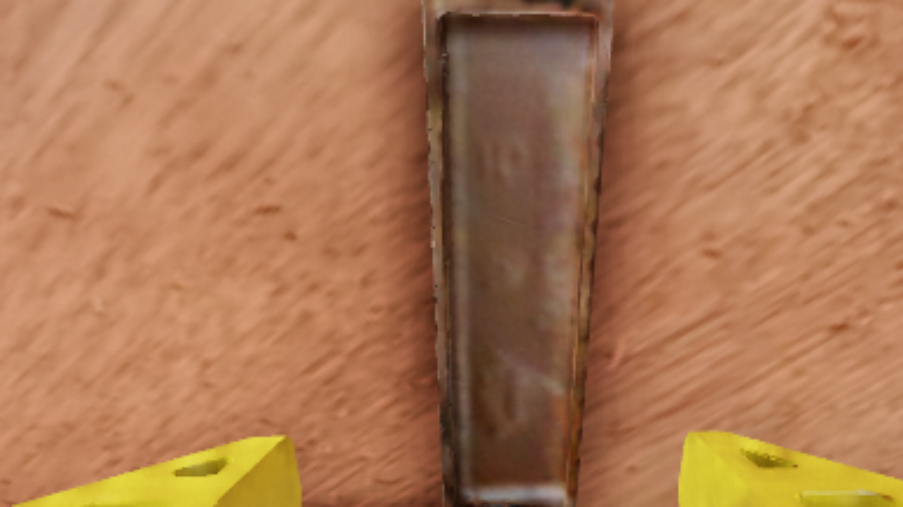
(1) Does the TCP fall short of pixel (651, 129) after 0.04 meters along its heading? True or false?
Solution: false
(2) What is the projected distance from the fingertips to pixel (73, 12) along the approach direction? Reply in plain English.
Solution: The axial distance from the jaws to pixel (73, 12) is 0.024 meters.
(3) What lateral offset separates pixel (651, 129) from the gripper's fingertips? Reply in plain English.
Solution: The lateral move that lines the hand up with pixel (651, 129) is 0.026 meters to the right.
(4) Pixel (621, 143) — how far ahead of the fingertips along the approach axis? Reply in plain English.
Solution: The forward offset of pixel (621, 143) from the gripper's fingertips along the gripper's pointing direction is 0.025 meters.
(5) To grab pixel (73, 12), do I steer left or right? Reply in plain English.
Solution: Pixel (73, 12) lies to the gripper's left.
(6) Quick one: is pixel (621, 143) leftward of the tool tip? True or false?
Solution: false
